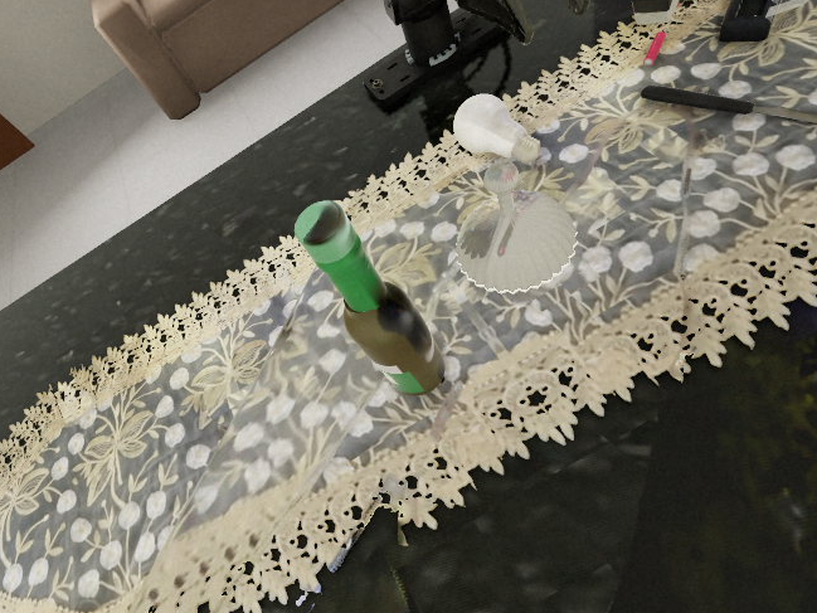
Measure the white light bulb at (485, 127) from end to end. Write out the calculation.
Actual size ≈ 7.8 cm
Endpoints: (462, 103), (513, 157)
Apparent size = √((513 - 462)² + (157 - 103)²) = 74 px
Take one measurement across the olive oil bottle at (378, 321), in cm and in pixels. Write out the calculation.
Actual size ≈ 5.1 cm
Endpoints: (352, 339), (411, 301)
Apparent size = √((411 - 352)² + (339 - 301)²) = 70 px
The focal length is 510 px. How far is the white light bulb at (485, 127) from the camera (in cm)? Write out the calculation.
Distance from the camera = focal length · actual size / apparent size = 510 · 7.8 / 74 = 53.8 cm
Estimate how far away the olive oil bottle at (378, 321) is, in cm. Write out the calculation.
Distance from the camera = focal length · actual size / apparent size = 510 · 5.1 / 70 = 37.2 cm
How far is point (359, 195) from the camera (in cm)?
62.2
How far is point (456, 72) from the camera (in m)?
0.673
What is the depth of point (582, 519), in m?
0.372
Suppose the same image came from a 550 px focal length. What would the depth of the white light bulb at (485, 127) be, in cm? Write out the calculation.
Distance from the camera = focal length · actual size / apparent size = 550 · 7.8 / 74 = 58.0 cm
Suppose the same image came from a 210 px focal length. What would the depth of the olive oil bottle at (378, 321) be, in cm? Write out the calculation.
Distance from the camera = focal length · actual size / apparent size = 210 · 5.1 / 70 = 15.3 cm
